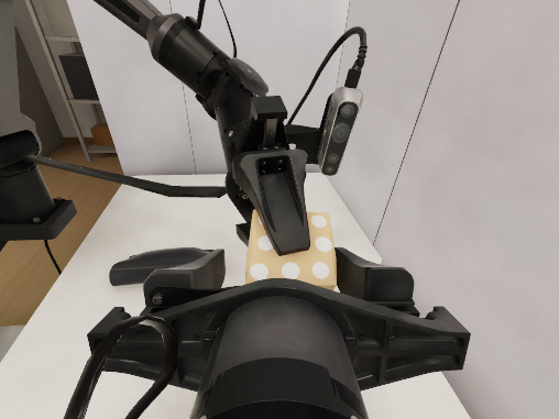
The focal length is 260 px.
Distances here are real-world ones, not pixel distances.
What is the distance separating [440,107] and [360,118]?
0.239 m

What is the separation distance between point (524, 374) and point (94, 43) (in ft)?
3.017

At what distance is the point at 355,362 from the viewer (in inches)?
4.64

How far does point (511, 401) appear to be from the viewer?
0.945 feet

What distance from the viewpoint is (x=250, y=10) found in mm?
591

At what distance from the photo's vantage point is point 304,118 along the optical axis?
2.444 ft

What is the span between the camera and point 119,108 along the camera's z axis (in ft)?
2.150

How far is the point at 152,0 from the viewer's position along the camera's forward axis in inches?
21.86

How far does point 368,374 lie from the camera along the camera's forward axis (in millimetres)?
119

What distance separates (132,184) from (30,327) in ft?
0.919

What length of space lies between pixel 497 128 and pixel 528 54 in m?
0.069

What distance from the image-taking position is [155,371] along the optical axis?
117 millimetres

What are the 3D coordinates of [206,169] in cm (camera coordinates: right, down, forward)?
(-22.3, -11.8, 78.3)

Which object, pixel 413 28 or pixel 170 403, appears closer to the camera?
pixel 170 403

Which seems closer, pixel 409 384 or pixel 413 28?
pixel 409 384

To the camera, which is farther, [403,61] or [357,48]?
[357,48]

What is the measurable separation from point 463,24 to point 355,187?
353mm

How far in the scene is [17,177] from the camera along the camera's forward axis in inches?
16.19

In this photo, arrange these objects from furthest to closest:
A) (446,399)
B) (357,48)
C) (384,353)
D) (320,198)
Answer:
(320,198) → (357,48) → (446,399) → (384,353)

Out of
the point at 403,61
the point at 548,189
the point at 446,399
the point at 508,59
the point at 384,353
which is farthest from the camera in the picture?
the point at 403,61

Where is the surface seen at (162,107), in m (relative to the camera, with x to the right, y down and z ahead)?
(-0.303, -0.263, 0.670)

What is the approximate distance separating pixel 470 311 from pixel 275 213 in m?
0.325

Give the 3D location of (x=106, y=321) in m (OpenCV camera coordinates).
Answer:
(-0.079, 0.051, 0.116)
